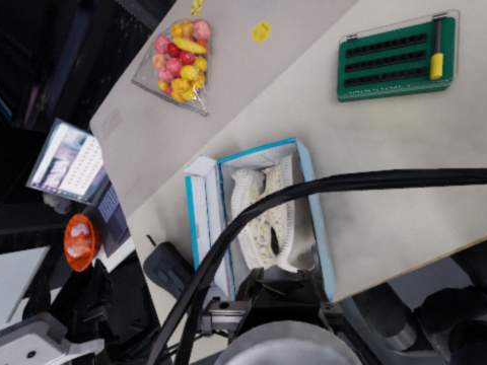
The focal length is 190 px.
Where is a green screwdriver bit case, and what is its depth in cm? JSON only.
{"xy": [430, 68], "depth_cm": 25.9}
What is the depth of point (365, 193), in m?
0.309
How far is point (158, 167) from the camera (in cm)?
51.1
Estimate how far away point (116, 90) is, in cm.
61.2
